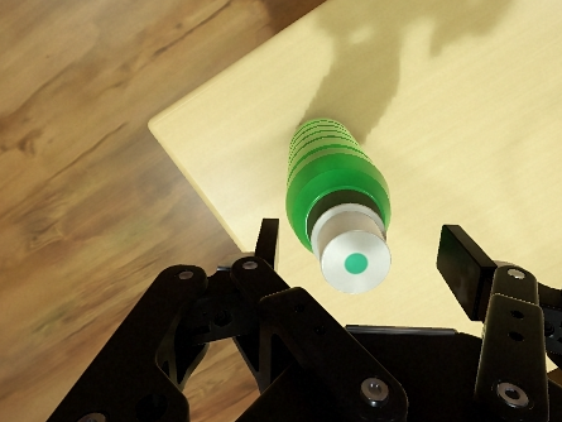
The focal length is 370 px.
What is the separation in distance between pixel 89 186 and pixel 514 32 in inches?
33.17

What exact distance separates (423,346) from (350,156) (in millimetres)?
129

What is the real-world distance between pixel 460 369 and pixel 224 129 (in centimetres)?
30.2

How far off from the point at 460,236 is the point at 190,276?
4.05 inches

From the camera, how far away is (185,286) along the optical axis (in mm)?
108

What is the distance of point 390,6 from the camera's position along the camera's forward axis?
30.0 centimetres

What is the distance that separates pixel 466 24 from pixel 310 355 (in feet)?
1.109

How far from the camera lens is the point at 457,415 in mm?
73

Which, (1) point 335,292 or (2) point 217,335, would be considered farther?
(1) point 335,292

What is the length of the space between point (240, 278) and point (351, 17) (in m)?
0.281

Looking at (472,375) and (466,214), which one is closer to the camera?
(472,375)

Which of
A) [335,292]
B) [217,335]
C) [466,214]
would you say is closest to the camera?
[217,335]

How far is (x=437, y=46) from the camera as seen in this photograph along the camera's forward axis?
311mm

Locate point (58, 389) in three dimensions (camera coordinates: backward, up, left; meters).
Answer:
(-1.080, -0.463, 0.580)

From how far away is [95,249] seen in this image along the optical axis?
913 millimetres

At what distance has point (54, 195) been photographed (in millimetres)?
863

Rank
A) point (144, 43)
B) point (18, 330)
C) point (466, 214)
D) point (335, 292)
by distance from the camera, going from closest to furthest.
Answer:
1. point (466, 214)
2. point (335, 292)
3. point (144, 43)
4. point (18, 330)

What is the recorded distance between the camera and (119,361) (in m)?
0.083

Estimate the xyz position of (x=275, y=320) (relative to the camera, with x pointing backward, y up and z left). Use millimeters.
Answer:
(-91, -25, 1)

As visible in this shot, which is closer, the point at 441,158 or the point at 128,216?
the point at 441,158

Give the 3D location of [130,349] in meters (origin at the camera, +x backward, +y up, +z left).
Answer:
(-0.086, -0.029, 0.032)

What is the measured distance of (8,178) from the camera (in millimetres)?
851

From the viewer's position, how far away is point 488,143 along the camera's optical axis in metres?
0.344
